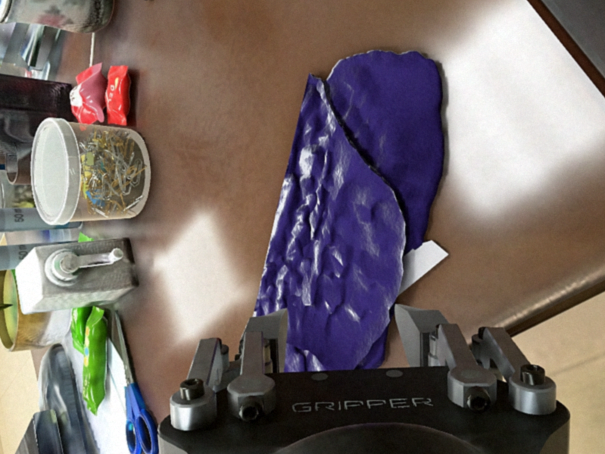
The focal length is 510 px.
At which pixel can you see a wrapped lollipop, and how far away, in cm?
[93, 102], 53.7 cm

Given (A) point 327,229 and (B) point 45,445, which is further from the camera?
(B) point 45,445

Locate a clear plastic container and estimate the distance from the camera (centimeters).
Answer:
(49, 144), 47.6 centimeters

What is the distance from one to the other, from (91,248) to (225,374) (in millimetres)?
397

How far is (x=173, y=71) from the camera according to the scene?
46.5cm

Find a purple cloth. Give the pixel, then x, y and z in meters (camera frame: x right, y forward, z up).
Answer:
[375,145], at (0.043, 0.296, 0.048)

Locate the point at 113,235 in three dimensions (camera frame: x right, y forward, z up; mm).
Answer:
(-206, 570, -9)

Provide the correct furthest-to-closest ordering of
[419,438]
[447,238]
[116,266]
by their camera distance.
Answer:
[116,266] → [447,238] → [419,438]

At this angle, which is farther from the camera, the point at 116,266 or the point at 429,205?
the point at 116,266

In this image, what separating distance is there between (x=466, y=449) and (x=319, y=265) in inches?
9.50

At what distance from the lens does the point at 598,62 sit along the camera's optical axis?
9.15 inches

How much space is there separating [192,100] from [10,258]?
0.942 feet

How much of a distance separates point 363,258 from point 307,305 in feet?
0.19

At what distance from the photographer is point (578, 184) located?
0.732 feet

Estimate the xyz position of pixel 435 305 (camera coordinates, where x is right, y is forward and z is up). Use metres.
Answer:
(0.074, 0.280, -0.043)

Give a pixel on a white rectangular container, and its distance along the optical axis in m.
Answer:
(48, 288), 0.475 m

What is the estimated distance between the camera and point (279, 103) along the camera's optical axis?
0.36 metres

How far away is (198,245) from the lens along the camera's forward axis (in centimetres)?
44.9

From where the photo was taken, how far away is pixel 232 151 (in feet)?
1.34

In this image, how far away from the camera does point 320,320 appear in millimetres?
333

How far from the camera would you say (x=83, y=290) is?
49.4 centimetres
